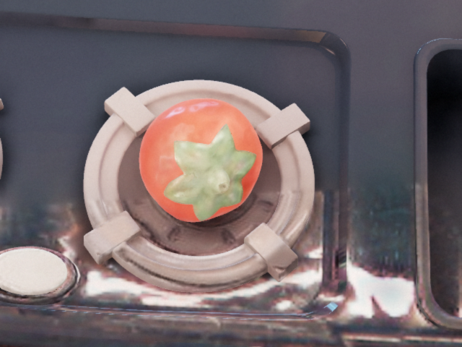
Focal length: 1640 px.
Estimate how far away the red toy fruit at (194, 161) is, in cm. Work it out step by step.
Real span: about 4.1 cm
Opposite edges: (145, 186), (255, 131)
Span in the image = sqrt((255 - 145)^2 + (186 - 131)^2) = 123 px
Distance = focal length * real span / span in the image = 1640 * 4.1 / 123 = 54.7 cm
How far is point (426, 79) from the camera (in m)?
0.590
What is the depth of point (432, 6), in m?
0.606
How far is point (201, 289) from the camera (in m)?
0.552
